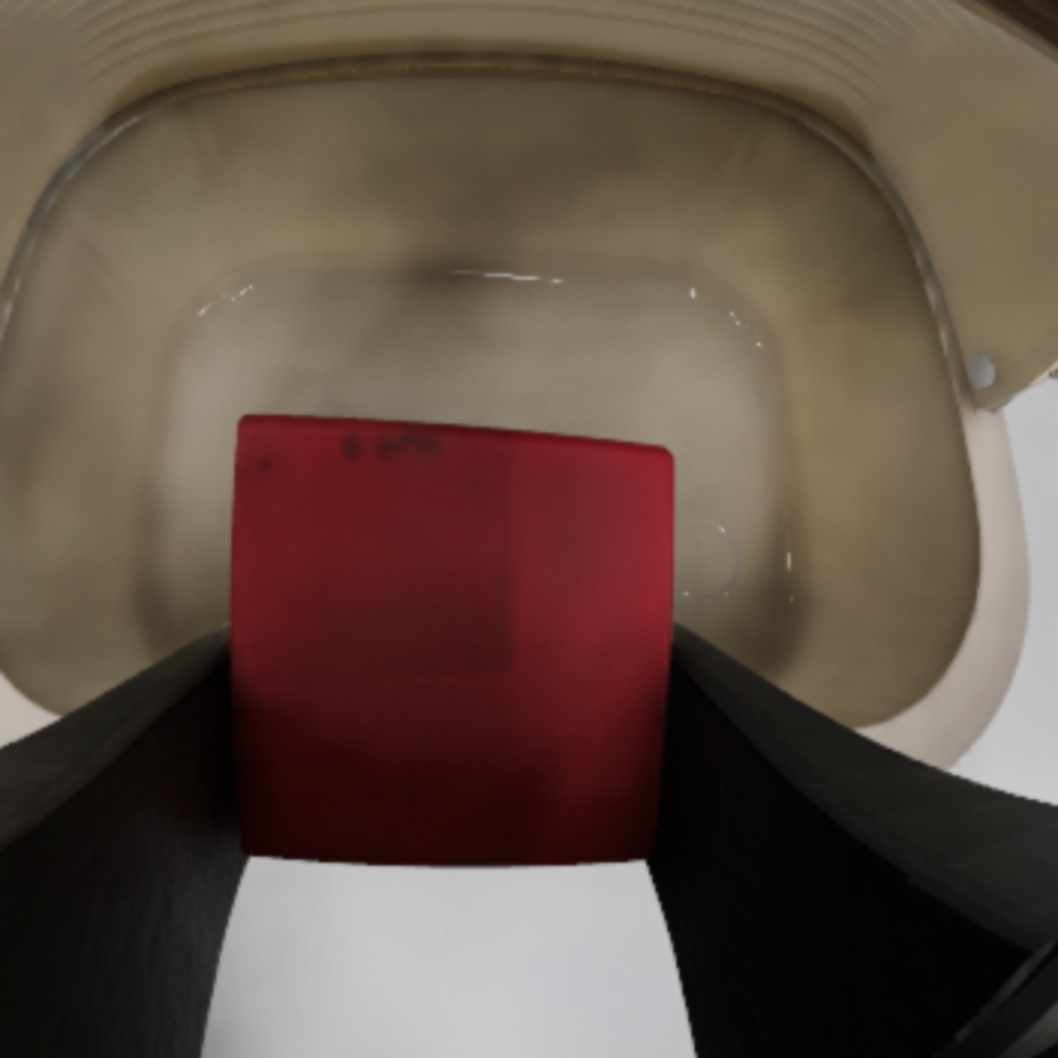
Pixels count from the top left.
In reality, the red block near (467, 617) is 4.8 cm wide.
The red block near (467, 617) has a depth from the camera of 6.5 cm.
